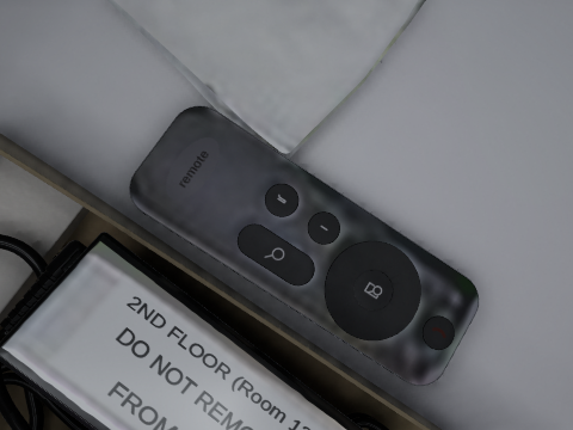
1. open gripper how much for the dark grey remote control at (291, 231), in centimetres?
Close to 4.8 centimetres.
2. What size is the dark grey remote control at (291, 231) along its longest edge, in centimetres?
It's 14.1 centimetres long.
